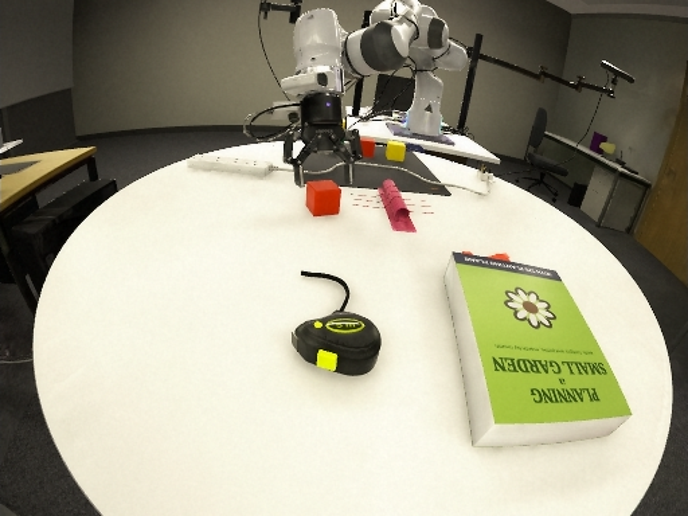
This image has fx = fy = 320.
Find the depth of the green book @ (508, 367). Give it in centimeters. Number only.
25.9
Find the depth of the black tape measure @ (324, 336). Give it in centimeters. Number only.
28.7
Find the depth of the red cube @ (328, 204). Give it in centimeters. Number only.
56.2
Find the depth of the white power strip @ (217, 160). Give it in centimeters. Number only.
73.6
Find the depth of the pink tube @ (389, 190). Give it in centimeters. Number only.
64.7
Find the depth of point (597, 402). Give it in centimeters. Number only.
22.0
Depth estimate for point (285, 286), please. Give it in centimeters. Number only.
39.8
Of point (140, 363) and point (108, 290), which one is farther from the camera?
point (108, 290)
